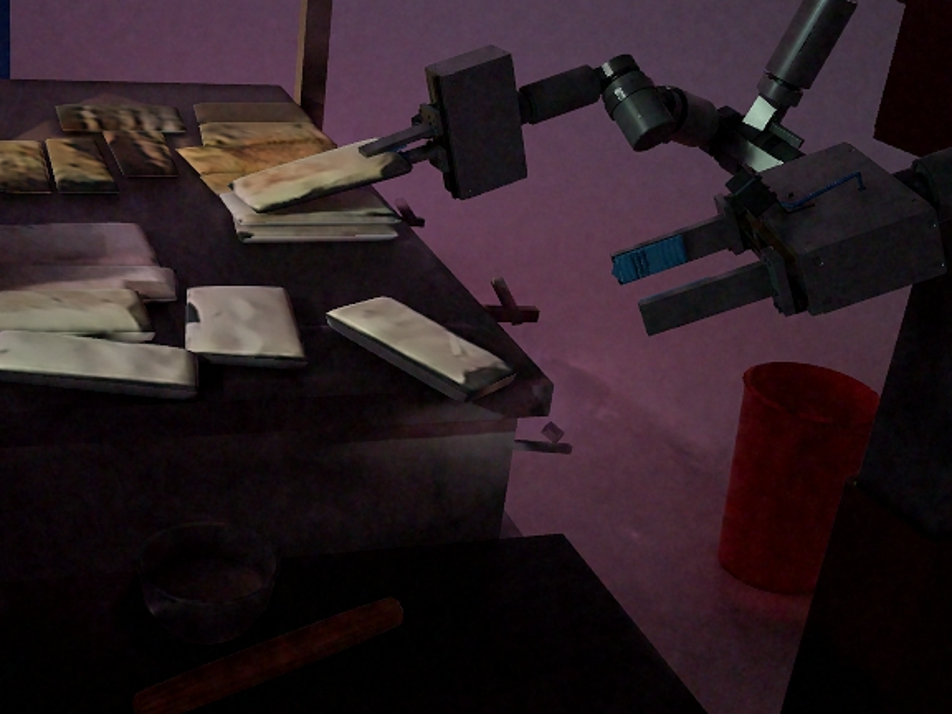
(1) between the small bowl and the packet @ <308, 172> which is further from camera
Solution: packet
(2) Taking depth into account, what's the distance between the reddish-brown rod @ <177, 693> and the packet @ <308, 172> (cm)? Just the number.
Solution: 64.2
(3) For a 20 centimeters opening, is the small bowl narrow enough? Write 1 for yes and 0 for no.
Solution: 1
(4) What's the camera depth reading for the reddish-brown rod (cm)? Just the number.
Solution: 89.2
